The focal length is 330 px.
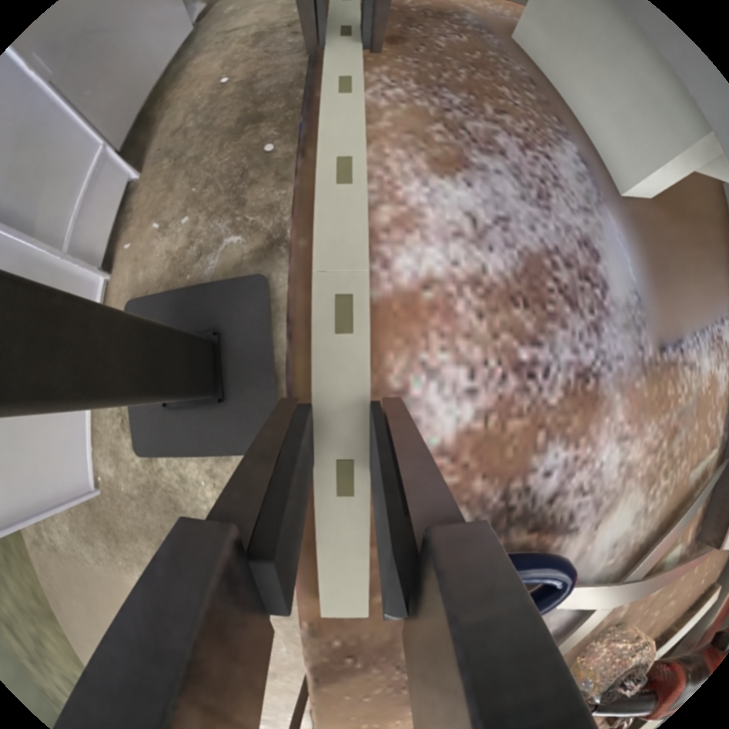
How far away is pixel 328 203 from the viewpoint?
0.235 feet

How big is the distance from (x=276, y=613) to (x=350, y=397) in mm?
47

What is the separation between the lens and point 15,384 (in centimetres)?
19.6

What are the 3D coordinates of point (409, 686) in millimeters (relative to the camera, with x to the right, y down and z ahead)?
(6, 40, 26)

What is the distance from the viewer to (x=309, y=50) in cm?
7.5

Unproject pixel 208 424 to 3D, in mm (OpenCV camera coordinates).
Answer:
(-421, 162, 798)

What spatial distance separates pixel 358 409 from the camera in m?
0.071

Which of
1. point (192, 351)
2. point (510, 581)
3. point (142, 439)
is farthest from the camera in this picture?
point (142, 439)

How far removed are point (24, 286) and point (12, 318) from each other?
0.134 feet

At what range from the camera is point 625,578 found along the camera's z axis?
76mm

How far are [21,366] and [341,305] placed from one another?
0.386 metres

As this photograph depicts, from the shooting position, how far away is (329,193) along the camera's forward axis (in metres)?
0.072

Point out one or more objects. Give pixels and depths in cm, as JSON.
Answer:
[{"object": "blue handled scissors", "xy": [553, 566], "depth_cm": 7.0}, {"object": "off-white trim strip", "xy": [334, 479], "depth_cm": 7.0}]

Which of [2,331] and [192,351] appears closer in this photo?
[2,331]

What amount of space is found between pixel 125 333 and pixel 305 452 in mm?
526

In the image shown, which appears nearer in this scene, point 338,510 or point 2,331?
point 338,510

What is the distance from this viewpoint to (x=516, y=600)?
0.019m

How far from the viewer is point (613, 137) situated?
78mm
